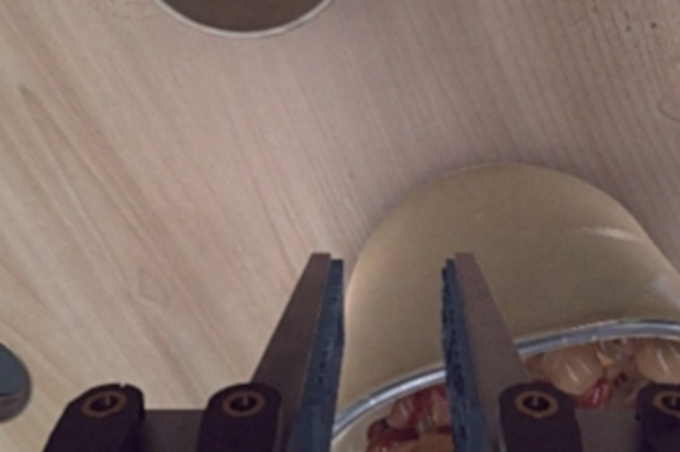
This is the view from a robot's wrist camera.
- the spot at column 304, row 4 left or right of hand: left
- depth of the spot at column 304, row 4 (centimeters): 22.2
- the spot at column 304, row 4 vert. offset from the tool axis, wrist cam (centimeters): 6.5 up
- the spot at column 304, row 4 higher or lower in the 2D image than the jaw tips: higher
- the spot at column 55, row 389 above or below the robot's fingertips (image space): below
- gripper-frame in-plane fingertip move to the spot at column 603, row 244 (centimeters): 6.9 right, 1.3 down
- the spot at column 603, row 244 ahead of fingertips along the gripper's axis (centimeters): 6.9
